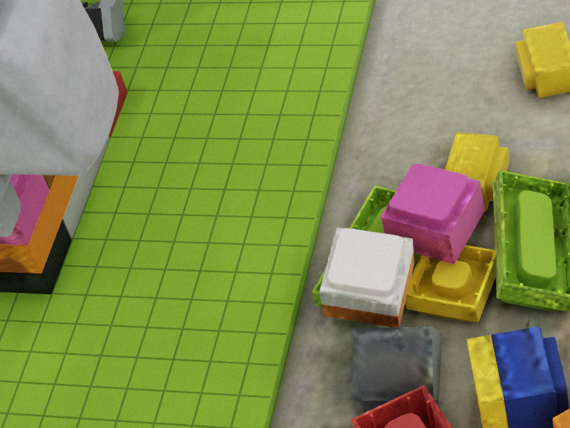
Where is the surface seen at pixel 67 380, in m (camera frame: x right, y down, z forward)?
(-0.092, 0.070, 0.678)

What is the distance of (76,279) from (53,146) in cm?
17.5

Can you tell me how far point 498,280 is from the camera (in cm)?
65.9

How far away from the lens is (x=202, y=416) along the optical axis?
652 mm

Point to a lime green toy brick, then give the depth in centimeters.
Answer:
(542, 206), 68.3 centimeters

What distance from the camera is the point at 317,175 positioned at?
2.396ft

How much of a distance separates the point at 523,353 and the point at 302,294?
118 mm

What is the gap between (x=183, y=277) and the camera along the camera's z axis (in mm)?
705

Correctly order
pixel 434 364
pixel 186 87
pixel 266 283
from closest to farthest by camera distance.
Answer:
1. pixel 434 364
2. pixel 266 283
3. pixel 186 87

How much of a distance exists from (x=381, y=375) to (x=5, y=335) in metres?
0.172

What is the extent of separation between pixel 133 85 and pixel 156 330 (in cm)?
15.7

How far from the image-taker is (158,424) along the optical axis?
65.3cm

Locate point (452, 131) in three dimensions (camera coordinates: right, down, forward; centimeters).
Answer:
(7.7, -3.8, 74.6)

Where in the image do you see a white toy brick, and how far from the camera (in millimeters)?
(361,269), 642 millimeters

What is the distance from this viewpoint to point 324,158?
0.737m

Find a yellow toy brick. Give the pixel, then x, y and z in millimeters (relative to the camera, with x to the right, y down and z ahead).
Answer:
[560, 71], at (126, -65, 737)

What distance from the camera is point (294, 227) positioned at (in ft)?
2.336

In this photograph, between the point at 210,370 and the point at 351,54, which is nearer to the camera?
the point at 210,370

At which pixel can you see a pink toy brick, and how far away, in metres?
(442, 221), 0.661 metres

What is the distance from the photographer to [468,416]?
63.9 centimetres

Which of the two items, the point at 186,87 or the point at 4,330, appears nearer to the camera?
the point at 4,330
